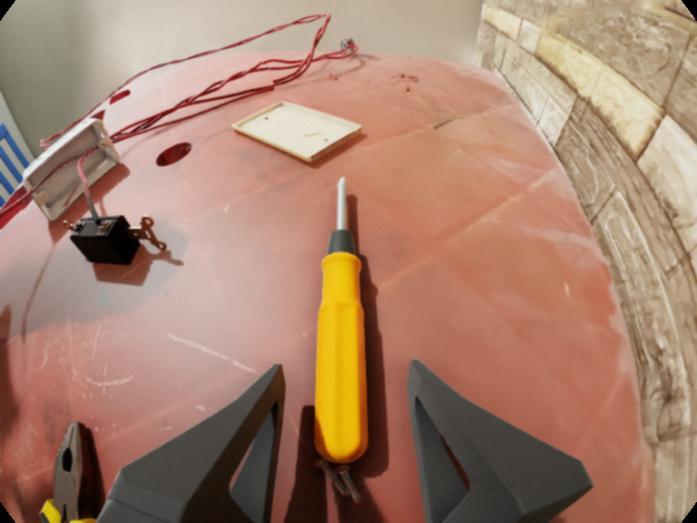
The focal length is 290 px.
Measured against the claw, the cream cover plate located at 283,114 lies left.
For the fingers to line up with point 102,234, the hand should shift 15 cm left.
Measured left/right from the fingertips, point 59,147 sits 28 cm left.
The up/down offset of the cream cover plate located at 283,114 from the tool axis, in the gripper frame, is 12 cm up.
